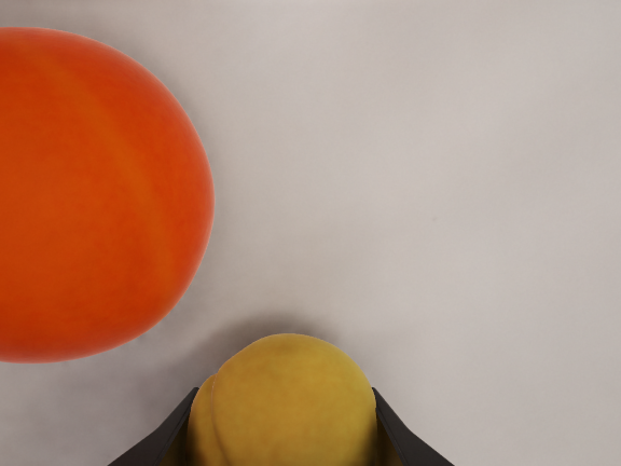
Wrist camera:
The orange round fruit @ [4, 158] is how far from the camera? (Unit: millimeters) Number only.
72
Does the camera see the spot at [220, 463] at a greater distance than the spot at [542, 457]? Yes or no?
No.
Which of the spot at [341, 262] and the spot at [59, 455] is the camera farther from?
spot at [59, 455]
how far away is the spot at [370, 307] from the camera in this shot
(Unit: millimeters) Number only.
170
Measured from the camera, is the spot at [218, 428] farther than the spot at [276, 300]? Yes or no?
No.
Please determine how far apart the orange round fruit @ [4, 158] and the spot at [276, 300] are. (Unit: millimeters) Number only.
109
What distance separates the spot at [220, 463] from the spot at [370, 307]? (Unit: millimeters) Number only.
76
